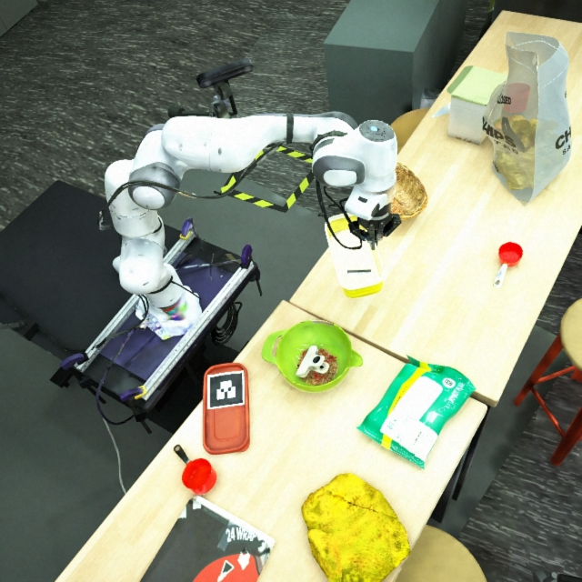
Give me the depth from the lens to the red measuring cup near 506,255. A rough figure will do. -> 147 cm
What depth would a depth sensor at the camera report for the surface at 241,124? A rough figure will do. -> 113 cm
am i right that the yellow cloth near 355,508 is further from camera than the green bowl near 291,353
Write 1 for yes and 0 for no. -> 0
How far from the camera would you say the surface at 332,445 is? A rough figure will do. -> 126 cm
